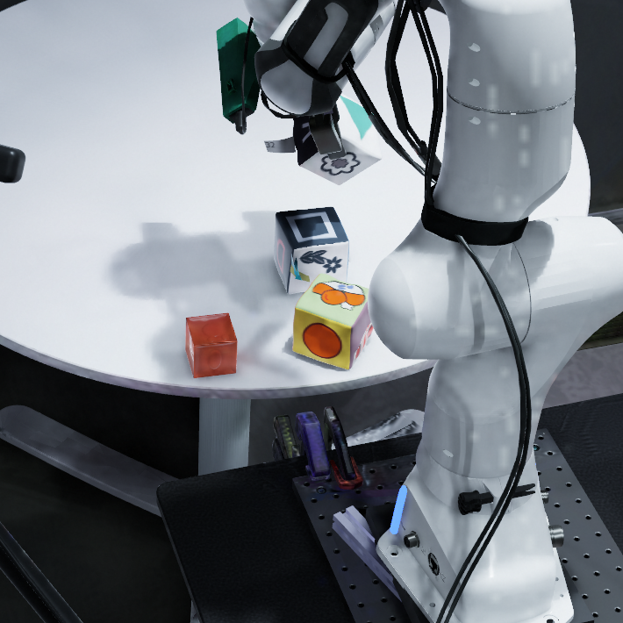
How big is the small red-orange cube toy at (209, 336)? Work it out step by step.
Physical size: about 7.3 cm
Edge pixels: (207, 315), (214, 375)
Apparent size = sqrt((214 - 207)^2 + (375 - 315)^2) = 60 px
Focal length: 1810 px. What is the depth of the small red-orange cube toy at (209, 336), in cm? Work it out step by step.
Distance = focal length * physical size / apparent size = 1810 * 7.3 / 60 = 220.2 cm
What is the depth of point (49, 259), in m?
2.34
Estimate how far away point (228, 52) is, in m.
2.10
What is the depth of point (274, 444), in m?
2.15
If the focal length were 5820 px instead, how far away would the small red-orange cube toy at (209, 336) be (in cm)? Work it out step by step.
Distance = focal length * physical size / apparent size = 5820 * 7.3 / 60 = 708.1 cm
